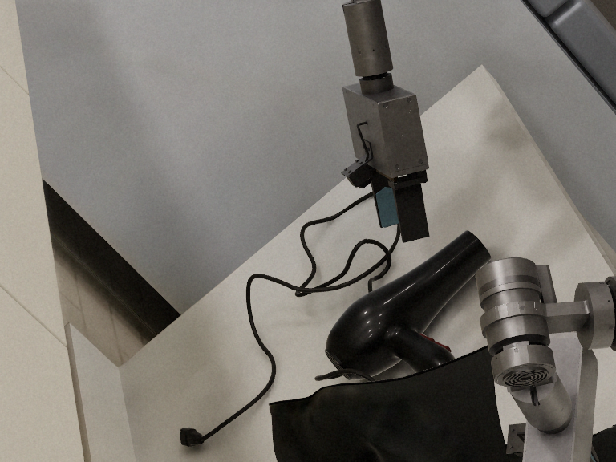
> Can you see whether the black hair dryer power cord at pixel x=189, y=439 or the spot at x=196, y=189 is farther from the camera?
spot at x=196, y=189
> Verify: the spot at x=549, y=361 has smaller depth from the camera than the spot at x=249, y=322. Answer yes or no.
yes
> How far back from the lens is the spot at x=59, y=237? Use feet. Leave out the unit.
10.9
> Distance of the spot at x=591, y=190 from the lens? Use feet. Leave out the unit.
10.9
